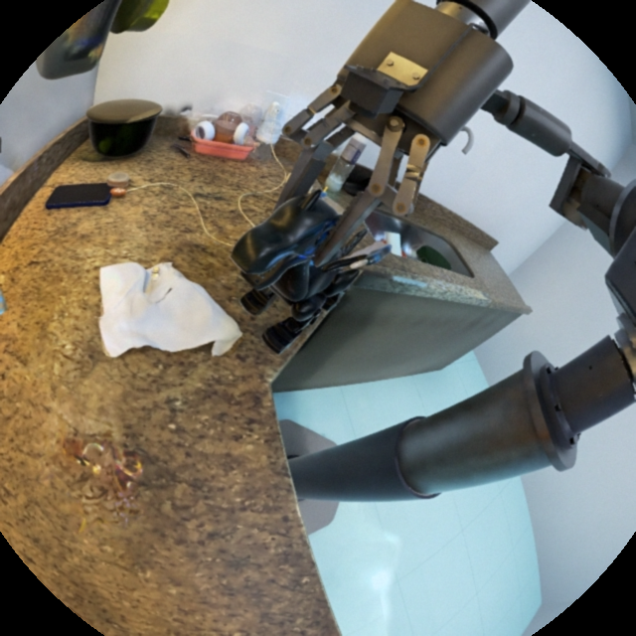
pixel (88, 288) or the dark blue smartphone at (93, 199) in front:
pixel (88, 288)
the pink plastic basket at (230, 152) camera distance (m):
0.597
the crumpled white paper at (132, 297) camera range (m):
0.275
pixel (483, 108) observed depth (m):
0.313
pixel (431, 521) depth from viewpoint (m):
1.123
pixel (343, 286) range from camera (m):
0.307
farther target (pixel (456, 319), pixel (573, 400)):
pixel (456, 319)
